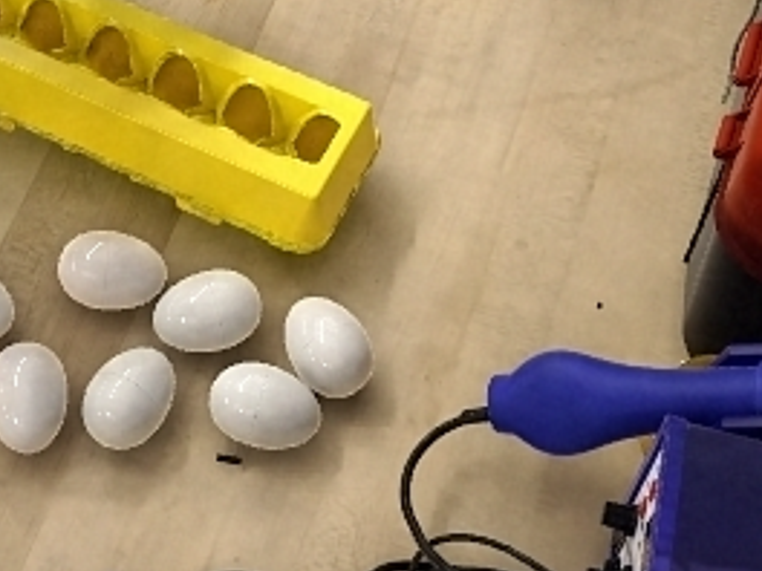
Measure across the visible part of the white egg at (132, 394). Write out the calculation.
Physical size ≈ 5.9 cm
Opposite edges: (92, 435), (167, 360)
Apparent size = √((167 − 92)² + (435 − 360)²) = 106 px
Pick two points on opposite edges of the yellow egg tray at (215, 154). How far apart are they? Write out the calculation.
Physical size ≈ 9.8 cm
Opposite edges: (111, 167), (172, 20)
Apparent size = √((172 − 111)² + (167 − 20)²) = 159 px
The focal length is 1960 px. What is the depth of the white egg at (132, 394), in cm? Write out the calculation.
Depth = focal length × physical size / apparent size = 1960 × 5.9 / 106 = 109.1 cm
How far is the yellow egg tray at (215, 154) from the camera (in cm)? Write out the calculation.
Depth = focal length × physical size / apparent size = 1960 × 9.8 / 159 = 120.8 cm
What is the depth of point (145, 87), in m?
1.205
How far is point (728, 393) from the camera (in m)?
0.990
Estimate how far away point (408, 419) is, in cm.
111.2
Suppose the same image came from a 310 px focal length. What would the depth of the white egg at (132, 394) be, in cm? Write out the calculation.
Depth = focal length × physical size / apparent size = 310 × 5.9 / 106 = 17.3 cm
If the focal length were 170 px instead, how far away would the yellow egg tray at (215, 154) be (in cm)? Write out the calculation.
Depth = focal length × physical size / apparent size = 170 × 9.8 / 159 = 10.5 cm
